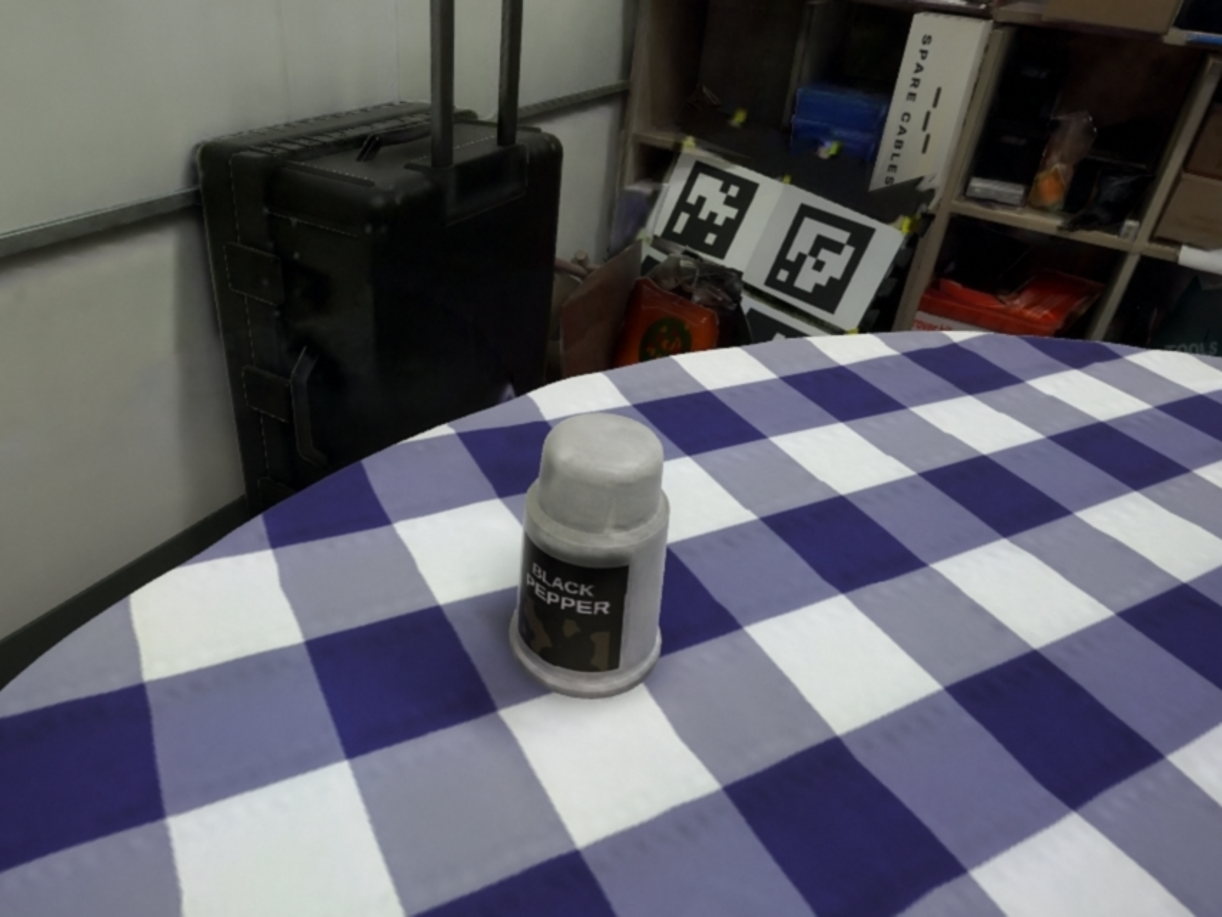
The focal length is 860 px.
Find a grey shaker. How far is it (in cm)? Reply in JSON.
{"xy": [580, 513], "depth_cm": 21.3}
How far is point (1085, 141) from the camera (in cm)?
161.8
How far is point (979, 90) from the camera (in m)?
1.568
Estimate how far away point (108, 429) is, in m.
1.082
